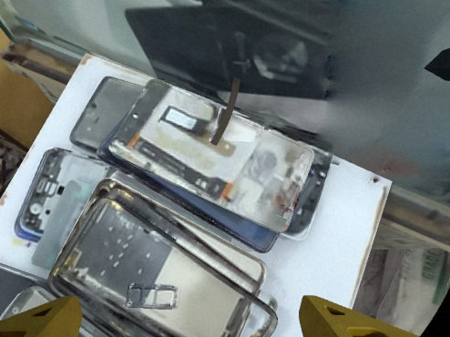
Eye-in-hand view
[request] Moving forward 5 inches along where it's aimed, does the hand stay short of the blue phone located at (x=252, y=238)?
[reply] No.
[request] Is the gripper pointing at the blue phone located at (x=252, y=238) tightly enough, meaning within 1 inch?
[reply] No.
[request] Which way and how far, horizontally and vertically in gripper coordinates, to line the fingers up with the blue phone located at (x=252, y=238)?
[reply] Right: 1.7 inches / down: 1.2 inches.
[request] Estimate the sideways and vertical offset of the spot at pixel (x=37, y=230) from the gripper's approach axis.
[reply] Left: 5.0 inches / down: 1.4 inches.
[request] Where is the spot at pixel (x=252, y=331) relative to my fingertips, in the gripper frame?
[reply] Right: 1.7 inches / down: 3.6 inches / forward: 1.8 inches.
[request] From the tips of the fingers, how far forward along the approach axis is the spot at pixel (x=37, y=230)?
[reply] 3.6 inches.
